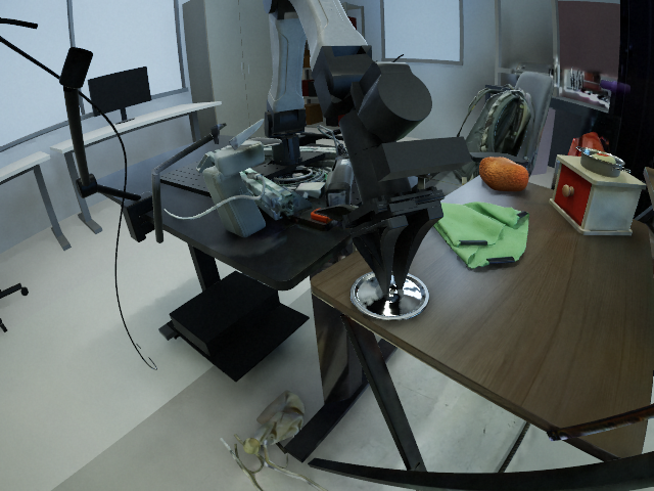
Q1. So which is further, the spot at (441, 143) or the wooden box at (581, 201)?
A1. the wooden box at (581, 201)

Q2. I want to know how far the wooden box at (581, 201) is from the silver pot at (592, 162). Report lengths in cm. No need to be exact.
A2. 8 centimeters

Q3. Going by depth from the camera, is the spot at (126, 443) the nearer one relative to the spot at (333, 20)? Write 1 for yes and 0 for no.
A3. 0

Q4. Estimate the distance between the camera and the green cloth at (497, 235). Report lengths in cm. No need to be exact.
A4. 50 centimeters

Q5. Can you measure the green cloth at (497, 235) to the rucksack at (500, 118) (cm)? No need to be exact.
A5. 97 centimeters

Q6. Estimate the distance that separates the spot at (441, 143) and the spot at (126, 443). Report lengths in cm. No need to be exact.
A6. 123 centimeters

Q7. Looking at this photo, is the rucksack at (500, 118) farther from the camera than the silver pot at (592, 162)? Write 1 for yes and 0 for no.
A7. 1

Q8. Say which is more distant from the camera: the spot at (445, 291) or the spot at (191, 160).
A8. the spot at (191, 160)

